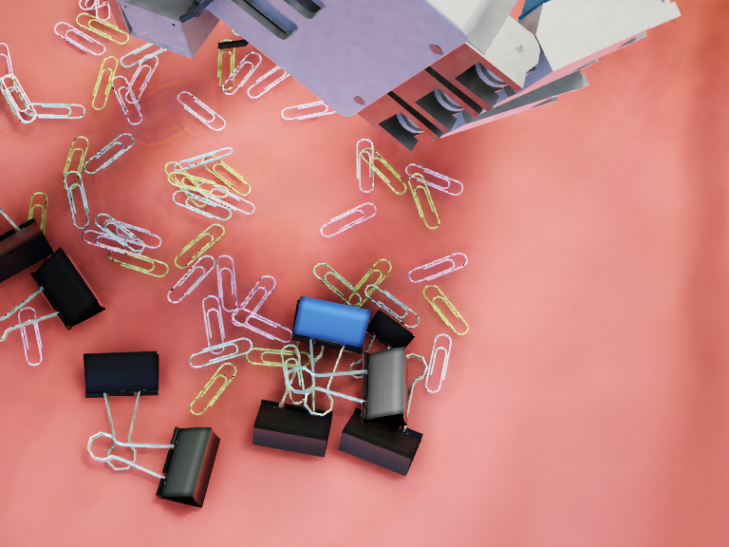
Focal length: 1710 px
The distance between the lens and the point at 390,355 is 70 cm.
The point at 563,69 is at a depth of 60 cm.
The point at 549,13 is at a depth of 59 cm.
